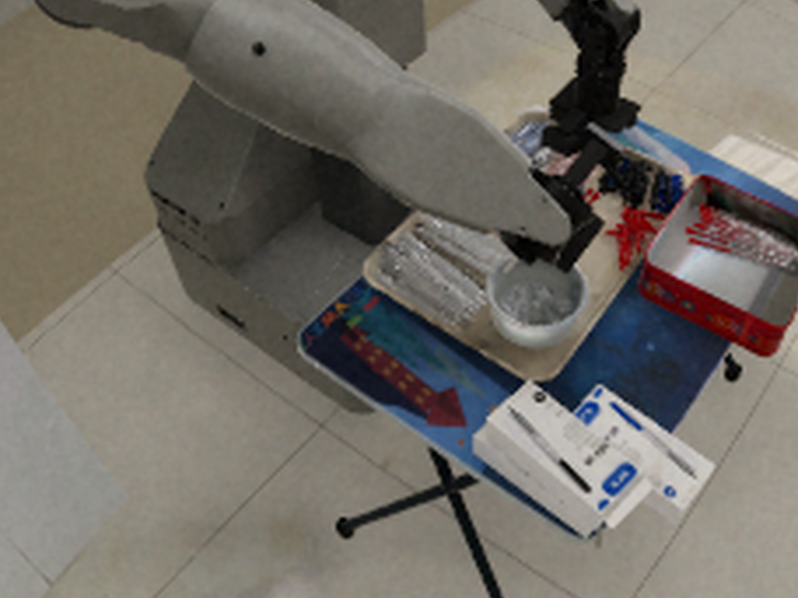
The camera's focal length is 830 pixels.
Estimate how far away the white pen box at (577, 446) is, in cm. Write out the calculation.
Physical span ≈ 16.5 cm
Opposite edges: (521, 388), (636, 506)
Span in the image = √((636 - 521)² + (506 - 388)²) = 165 px
Distance from the camera = focal length · physical span / span in the image = 830 · 16.5 / 165 = 83.0 cm
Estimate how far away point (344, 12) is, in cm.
96.3
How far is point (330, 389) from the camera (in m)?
1.352
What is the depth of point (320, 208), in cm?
140.2
